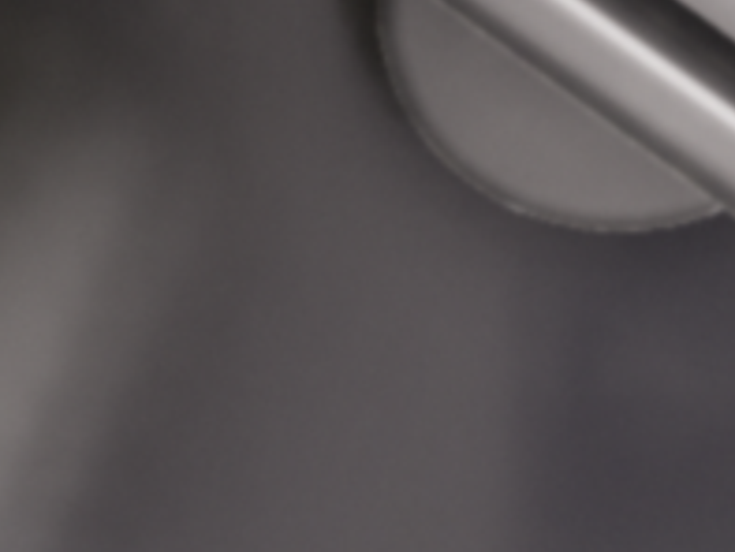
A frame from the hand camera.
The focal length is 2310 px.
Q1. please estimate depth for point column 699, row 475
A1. 24.9cm or so.

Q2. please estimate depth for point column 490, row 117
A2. 21.8cm or so.

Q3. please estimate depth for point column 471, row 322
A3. 24.4cm or so.

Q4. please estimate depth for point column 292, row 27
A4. 23.2cm or so.

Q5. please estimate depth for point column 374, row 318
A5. 24.5cm or so.

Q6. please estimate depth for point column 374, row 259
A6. 24.2cm or so.

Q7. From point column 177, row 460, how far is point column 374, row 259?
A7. Estimated: 3.4cm.

